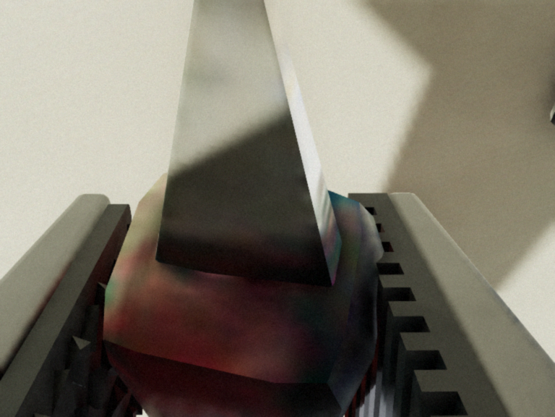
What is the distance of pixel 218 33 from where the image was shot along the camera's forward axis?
2.7cm

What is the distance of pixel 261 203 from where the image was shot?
3.7 centimetres

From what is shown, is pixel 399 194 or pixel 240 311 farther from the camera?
pixel 399 194

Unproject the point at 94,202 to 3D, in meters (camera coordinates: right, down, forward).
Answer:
(-0.018, -0.001, 0.063)

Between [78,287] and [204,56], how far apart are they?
26 millimetres

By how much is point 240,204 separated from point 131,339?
1.5cm

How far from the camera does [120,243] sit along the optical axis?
0.198ft

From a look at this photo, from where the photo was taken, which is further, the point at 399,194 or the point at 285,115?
the point at 399,194

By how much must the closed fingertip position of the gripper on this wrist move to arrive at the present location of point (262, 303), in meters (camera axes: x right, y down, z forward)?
(0.002, -0.003, -0.024)

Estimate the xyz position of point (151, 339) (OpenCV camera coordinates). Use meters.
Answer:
(-0.009, 0.009, 0.045)

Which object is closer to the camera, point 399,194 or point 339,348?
point 339,348

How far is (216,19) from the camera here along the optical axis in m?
0.03

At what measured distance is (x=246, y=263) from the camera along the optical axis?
4.4 cm

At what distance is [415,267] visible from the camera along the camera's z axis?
1.96 inches

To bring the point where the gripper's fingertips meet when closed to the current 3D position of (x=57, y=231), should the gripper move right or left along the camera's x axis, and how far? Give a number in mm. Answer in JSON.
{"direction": "left", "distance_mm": 16}

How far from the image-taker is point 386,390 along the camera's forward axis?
0.149ft

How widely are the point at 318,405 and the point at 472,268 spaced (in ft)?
0.05

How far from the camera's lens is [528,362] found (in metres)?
0.04

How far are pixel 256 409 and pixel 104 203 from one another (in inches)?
1.09

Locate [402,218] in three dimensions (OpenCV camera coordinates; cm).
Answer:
(1.2, 0.1, 6.0)

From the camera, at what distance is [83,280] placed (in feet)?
0.16

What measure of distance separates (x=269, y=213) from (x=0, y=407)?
0.02 meters

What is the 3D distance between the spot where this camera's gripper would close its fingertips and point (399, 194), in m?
0.02

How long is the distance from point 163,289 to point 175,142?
0.01 metres
